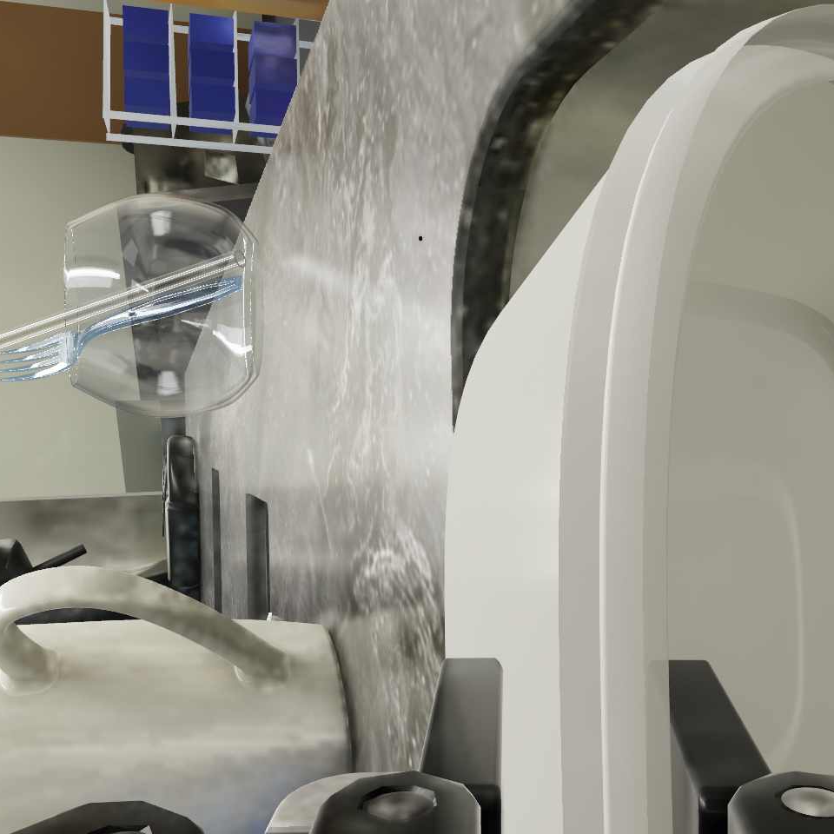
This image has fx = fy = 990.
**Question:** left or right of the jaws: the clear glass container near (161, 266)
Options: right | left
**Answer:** left

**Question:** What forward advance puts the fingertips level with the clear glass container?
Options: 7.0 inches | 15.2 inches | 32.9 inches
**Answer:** 15.2 inches

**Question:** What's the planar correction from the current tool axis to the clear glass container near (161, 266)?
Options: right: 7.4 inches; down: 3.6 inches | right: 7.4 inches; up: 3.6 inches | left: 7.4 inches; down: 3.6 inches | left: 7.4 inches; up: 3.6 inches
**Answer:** left: 7.4 inches; up: 3.6 inches

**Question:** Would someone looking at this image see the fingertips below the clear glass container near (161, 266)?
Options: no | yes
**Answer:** yes

